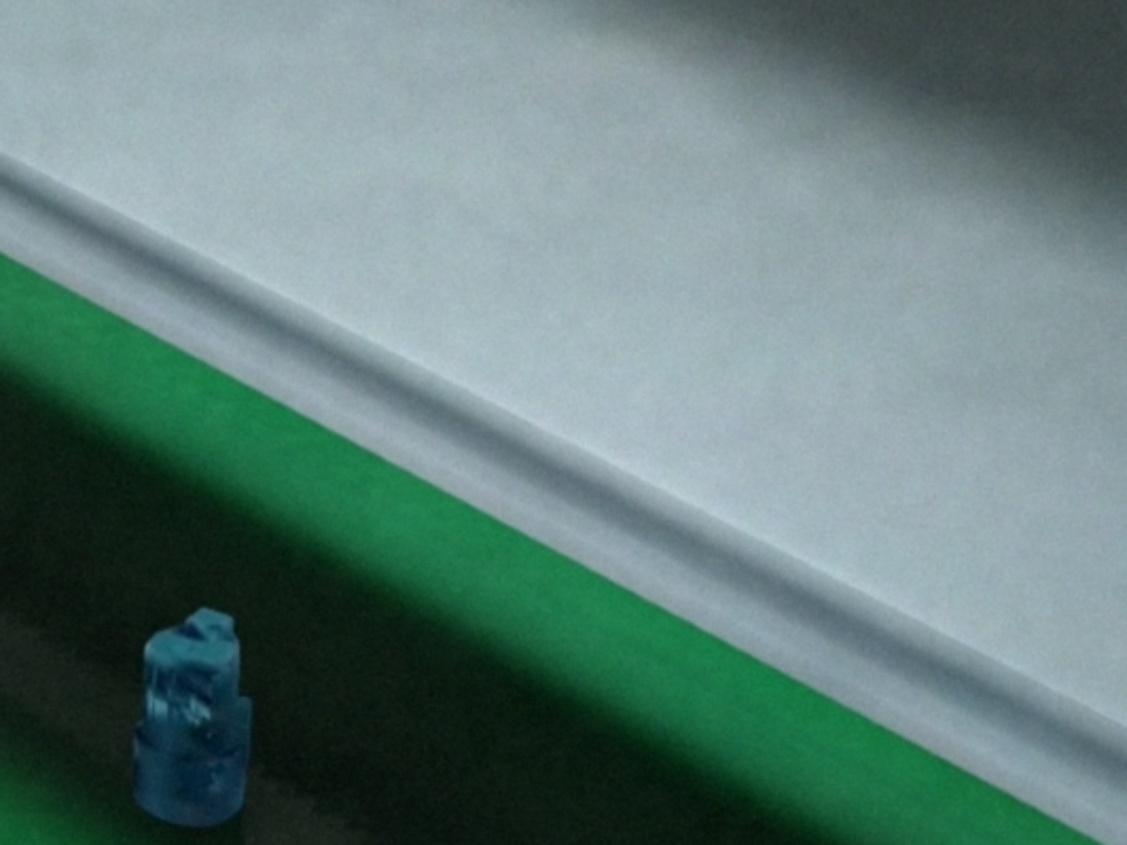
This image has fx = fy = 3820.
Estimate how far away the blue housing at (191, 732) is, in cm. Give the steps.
Real size: about 8.5 cm
Edge pixels: (186, 825), (199, 609)
Size in pixels = sqrt((199 - 186)^2 + (825 - 609)^2) = 216 px
Distance = focal length * real size / size in pixels = 3820 * 8.5 / 216 = 150.3 cm
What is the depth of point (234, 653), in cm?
147.7
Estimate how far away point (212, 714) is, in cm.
147.7
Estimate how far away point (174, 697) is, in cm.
147.6
